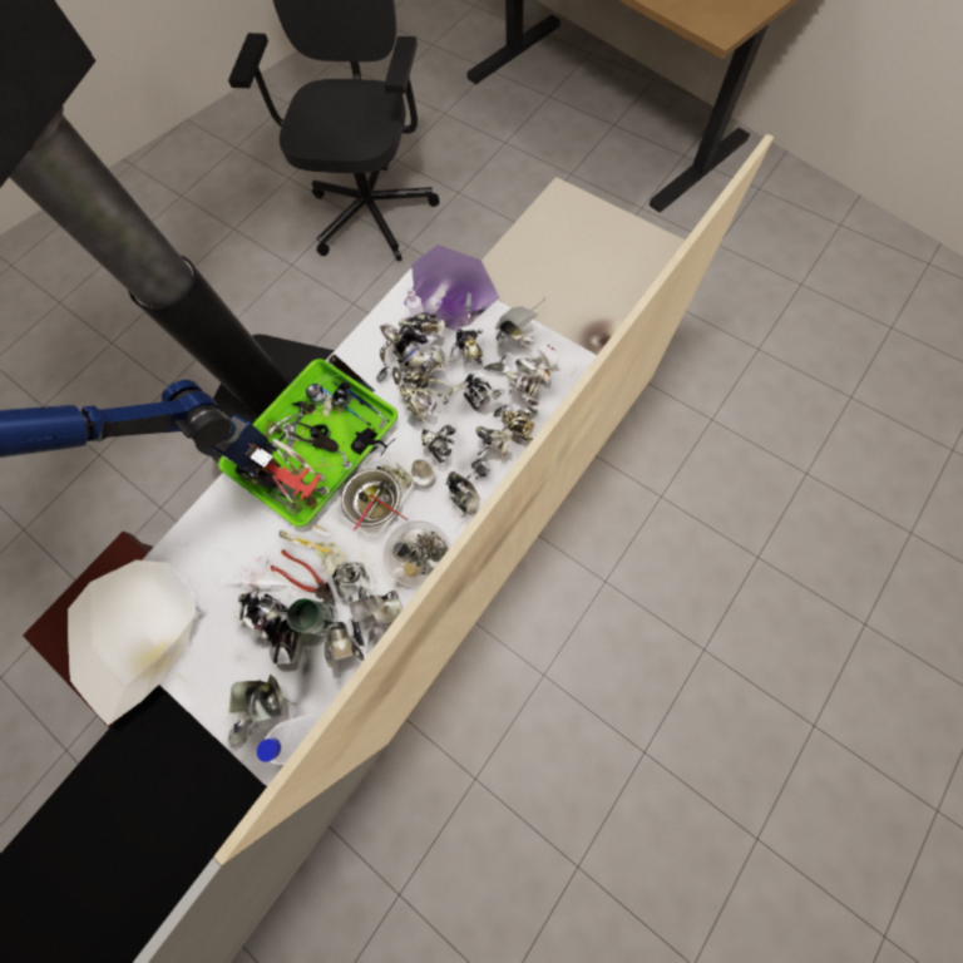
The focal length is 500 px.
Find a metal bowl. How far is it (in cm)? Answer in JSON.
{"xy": [349, 497], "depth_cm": 120.1}
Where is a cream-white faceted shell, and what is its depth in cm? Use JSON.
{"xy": [112, 672], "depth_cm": 106.2}
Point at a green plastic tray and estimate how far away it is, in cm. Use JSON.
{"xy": [310, 455], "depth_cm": 125.8}
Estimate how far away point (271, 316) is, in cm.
231.9
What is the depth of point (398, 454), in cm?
125.3
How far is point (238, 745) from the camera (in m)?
1.058
